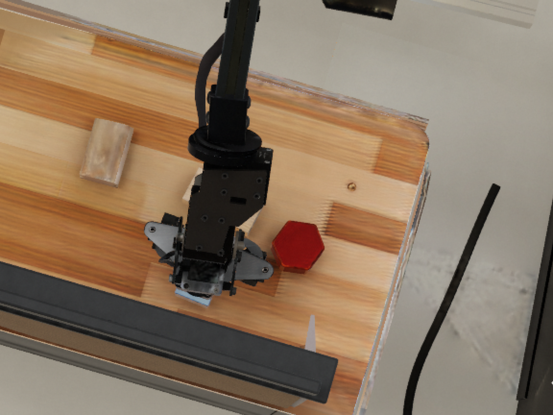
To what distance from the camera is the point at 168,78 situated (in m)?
1.916

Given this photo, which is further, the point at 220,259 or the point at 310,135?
the point at 310,135

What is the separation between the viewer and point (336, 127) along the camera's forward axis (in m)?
1.916

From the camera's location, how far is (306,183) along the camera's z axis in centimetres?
191.0

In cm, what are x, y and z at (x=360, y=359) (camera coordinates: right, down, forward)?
(6.9, 12.4, 189.5)

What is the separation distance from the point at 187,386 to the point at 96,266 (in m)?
0.187

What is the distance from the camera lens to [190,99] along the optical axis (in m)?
1.914

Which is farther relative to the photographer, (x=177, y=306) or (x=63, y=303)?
(x=177, y=306)

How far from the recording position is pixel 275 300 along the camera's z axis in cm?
189.8

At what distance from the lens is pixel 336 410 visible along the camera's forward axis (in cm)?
189.0

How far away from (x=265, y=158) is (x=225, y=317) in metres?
0.319

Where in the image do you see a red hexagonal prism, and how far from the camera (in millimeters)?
(296, 237), 1863 millimeters

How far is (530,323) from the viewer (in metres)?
2.440

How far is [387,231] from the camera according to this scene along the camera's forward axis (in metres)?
1.908

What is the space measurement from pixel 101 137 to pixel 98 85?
0.056 meters

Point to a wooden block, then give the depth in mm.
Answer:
(110, 143), 1876 mm

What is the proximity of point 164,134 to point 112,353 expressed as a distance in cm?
23.2

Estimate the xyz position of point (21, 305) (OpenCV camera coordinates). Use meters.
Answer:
(-0.164, 0.063, 1.493)
